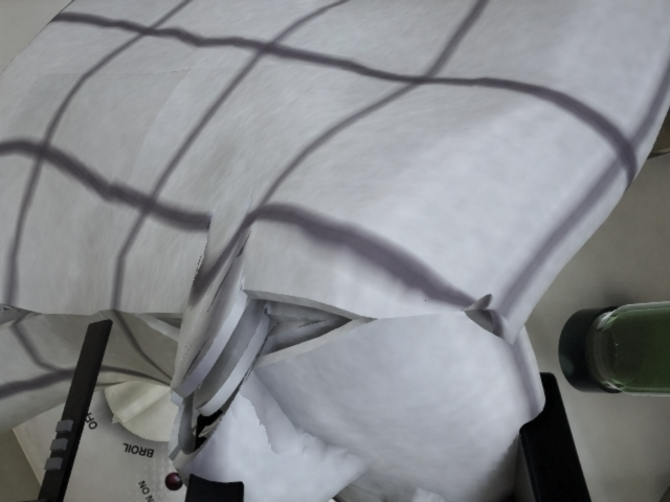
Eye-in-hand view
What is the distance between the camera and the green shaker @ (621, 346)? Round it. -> 0.43 meters
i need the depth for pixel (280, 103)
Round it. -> 0.15 meters
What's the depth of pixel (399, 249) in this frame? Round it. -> 0.11 meters
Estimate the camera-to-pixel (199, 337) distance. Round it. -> 0.12 meters
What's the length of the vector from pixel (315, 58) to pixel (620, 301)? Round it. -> 0.36 meters
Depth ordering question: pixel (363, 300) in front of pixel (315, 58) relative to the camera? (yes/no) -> yes
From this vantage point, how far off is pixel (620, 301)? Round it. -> 0.47 meters
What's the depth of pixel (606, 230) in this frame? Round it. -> 0.46 meters
